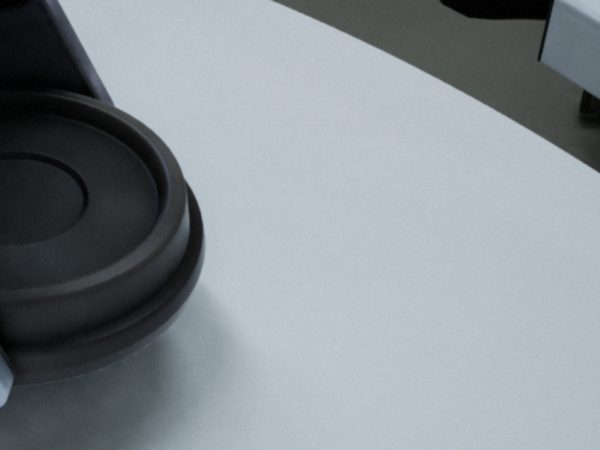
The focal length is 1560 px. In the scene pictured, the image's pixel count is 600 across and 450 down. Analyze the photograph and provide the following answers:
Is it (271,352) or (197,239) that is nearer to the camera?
(197,239)

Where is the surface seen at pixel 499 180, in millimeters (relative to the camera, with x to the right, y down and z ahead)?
(52, -12, 408)

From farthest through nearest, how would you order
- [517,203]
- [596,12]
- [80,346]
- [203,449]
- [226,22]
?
[596,12] > [226,22] > [517,203] > [203,449] > [80,346]

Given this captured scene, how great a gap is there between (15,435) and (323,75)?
6.32 inches

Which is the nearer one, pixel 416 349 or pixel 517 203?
pixel 416 349

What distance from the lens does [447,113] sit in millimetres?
431

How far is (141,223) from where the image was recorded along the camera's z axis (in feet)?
1.04

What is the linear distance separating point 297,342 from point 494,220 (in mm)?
71

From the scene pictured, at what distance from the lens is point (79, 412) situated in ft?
1.08

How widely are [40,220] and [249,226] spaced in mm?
78

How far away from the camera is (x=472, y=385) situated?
346 millimetres

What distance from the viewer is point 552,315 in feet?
1.21

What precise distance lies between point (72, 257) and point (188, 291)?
2.6cm

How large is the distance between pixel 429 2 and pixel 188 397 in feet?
5.48

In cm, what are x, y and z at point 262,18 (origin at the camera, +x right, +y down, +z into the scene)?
(-1.1, -6.1, 46.1)

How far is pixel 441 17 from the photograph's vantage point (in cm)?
193.9

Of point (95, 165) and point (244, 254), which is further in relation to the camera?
point (244, 254)

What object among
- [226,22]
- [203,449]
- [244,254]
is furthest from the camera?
[226,22]

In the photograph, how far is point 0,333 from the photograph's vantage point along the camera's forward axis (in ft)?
0.96

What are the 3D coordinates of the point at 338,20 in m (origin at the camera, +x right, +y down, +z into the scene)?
(0.047, -0.250, 1.910)

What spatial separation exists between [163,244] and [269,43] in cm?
15.4

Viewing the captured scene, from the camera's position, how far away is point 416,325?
360 mm

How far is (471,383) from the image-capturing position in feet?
1.14
